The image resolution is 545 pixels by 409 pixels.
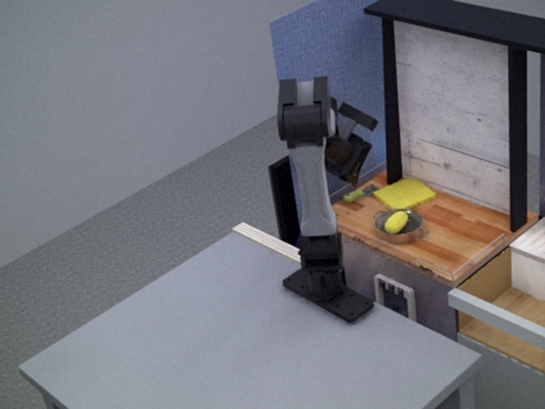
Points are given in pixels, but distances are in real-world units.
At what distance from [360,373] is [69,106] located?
244.7 centimetres

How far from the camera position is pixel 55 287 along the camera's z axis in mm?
3675

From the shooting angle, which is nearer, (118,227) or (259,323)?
(259,323)

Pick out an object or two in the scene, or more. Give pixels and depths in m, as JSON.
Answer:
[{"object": "slotted spatula", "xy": [353, 196], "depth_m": 2.186}, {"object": "yellow corn cob", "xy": [401, 219], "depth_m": 2.037}, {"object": "yellow cloth", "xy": [402, 194], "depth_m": 2.178}]

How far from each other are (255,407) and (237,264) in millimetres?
443

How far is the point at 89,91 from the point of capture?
3889 millimetres

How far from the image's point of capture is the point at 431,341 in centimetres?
175.4

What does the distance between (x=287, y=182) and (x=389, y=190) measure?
0.235m

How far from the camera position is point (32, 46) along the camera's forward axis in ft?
11.972

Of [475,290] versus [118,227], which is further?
[118,227]

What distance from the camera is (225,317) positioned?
190.1 cm

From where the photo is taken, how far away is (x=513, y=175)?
1.928 m

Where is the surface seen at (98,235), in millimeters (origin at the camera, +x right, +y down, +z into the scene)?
(-718, 128, 3955)

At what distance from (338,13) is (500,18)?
1.178 feet

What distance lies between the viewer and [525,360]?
185.4cm

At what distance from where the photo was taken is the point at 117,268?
12.227 ft

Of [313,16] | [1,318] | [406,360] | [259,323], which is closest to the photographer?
[406,360]

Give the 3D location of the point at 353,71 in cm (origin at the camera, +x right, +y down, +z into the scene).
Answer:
(18.3, -29.9, 214.8)
